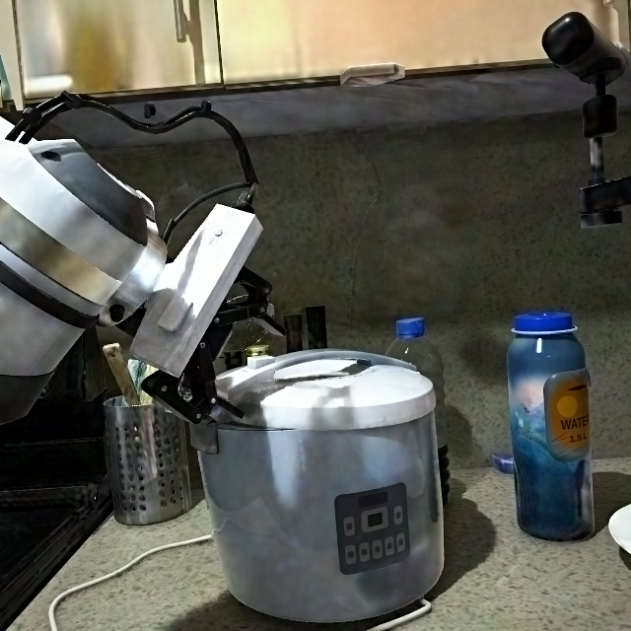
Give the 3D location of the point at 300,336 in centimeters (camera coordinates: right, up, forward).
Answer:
(-2.4, -3.3, 97.2)

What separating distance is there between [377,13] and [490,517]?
675mm

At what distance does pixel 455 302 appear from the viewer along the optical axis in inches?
40.90

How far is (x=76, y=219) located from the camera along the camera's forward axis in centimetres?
34.1

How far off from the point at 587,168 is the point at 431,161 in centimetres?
25.8

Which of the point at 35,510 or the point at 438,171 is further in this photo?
the point at 438,171

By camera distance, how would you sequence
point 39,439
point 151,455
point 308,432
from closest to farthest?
point 308,432 < point 151,455 < point 39,439

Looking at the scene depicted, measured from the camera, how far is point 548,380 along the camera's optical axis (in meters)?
0.739

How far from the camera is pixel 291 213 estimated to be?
1032mm

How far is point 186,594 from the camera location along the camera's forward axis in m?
0.703

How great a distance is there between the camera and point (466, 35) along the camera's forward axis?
759 millimetres

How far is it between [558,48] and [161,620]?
64.1 centimetres

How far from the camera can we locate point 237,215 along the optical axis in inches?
18.57

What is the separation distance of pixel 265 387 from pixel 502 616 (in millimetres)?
324

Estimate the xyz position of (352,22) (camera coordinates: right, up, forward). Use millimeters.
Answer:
(45, 361, 759)

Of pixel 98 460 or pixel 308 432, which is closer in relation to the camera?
pixel 308 432

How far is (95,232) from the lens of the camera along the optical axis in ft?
1.138
